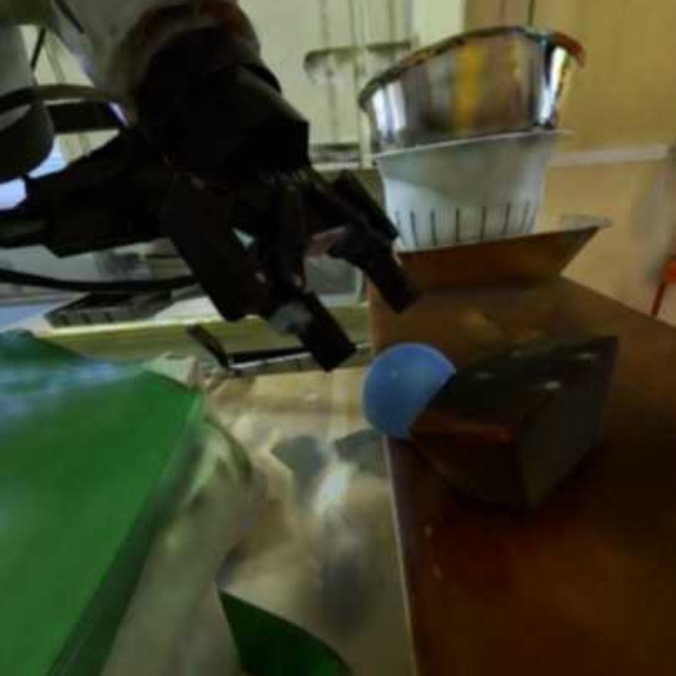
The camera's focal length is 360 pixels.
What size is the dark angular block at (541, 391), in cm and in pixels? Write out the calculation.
Physical span: about 10.1 cm
Edge pixels: (453, 483), (596, 335)
Span in the image = sqrt((596 - 453)^2 + (483 - 335)^2) = 206 px
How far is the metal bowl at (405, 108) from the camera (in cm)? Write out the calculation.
Physical span: about 25.3 cm
Edge pixels: (359, 100), (583, 70)
Span in the image = sqrt((583 - 359)^2 + (100 - 70)^2) = 226 px
Depth = focal length * physical span / span in the image = 360 * 25.3 / 226 = 40.3 cm
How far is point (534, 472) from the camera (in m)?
0.148
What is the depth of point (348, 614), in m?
0.273
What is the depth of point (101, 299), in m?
1.132
